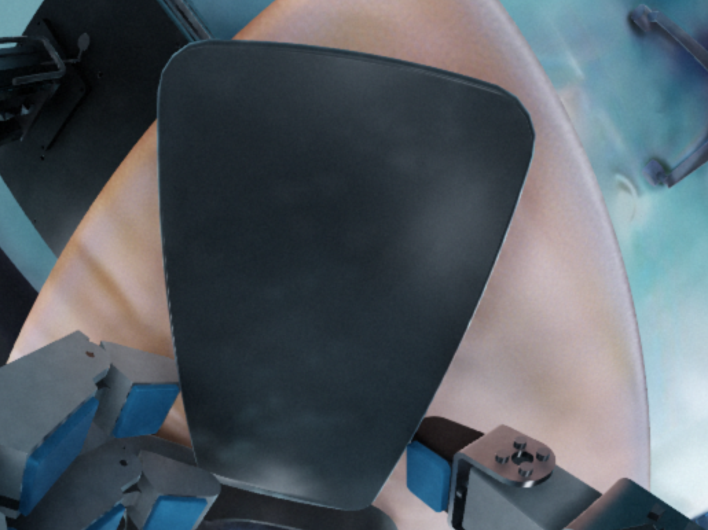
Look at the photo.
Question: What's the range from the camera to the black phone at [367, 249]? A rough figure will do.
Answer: Its depth is about 8 centimeters.

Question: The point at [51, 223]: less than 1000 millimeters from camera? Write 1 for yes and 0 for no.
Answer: 1

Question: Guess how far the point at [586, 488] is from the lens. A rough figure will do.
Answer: That's 7 centimeters.

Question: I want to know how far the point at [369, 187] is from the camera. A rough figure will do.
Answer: Depth: 7 centimeters.

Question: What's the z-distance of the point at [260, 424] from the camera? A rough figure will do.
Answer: Depth: 11 centimeters.

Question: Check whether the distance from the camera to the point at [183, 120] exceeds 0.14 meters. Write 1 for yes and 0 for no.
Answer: 0

